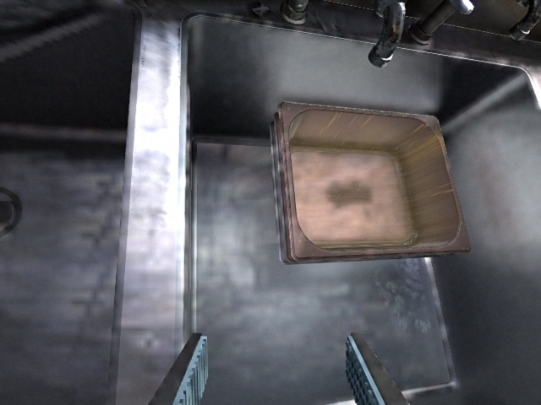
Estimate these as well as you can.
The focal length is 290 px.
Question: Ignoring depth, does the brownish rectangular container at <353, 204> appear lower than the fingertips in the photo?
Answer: No.

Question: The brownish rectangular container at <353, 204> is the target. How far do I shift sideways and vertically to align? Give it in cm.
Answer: 15.7 cm right and 2.8 cm up, roughly.

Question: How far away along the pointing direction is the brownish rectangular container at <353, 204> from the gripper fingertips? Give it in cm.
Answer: Still 41.4 cm.

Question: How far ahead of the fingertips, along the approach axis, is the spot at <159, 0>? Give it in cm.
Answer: Around 20.1 cm forward.

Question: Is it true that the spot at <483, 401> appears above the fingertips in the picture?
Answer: No.

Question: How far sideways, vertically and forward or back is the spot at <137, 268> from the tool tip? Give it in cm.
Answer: The fingertips need to go 11.3 cm left, 1.3 cm up and 8.8 cm forward.

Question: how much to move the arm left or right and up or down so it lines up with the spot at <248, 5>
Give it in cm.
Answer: Jog 2.9 cm left and 29.3 cm up.

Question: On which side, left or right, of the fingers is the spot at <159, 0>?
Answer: That's left.

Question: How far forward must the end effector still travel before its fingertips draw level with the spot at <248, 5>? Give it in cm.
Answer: I'd say 23.2 cm.

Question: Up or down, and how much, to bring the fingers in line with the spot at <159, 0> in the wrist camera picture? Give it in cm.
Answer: 28.2 cm up relative to the gripper axis.

